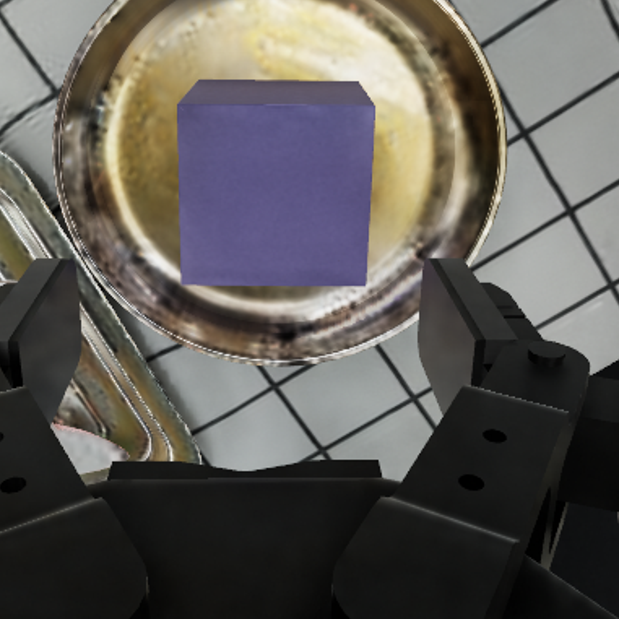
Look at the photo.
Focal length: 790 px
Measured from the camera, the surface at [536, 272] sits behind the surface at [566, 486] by 9 in.
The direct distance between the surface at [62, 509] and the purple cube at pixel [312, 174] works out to 6 in.
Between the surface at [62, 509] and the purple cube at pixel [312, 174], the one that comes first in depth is the surface at [62, 509].
